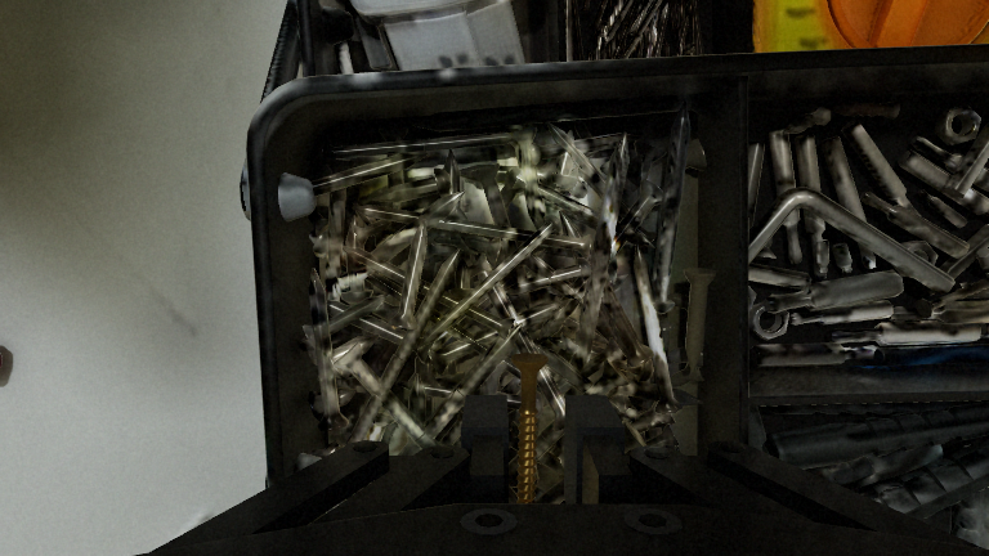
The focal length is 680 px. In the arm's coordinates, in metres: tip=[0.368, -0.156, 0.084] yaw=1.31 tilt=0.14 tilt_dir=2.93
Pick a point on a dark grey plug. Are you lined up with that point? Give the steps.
Dark grey plug: pixel (953, 418)
Going straight down, the gripper lands at: (534, 436)
Gap right in the image ≈ 0.078 m
Gap up in the image ≈ 0.002 m
Image right, in the arm's axes = (cos(yaw), sin(yaw)) = (cos(1.31), sin(1.31)) = (0.258, 0.966)
Image up, in the arm's axes = (-sin(yaw), cos(yaw)) = (-0.966, 0.258)
Move = gap right × image right + gap up × image up = 0.078 × (0.258, 0.966) + 0.002 × (-0.966, 0.258) = (0.018, 0.076) m
New position = tip + move = (0.368, -0.156) + (0.018, 0.076) = (0.386, -0.080) m
Distance to move = √(0.018² + 0.076²) = 0.078 m
Lined up (within 0.02 m)? 0.078 ≥ 0.02, so no
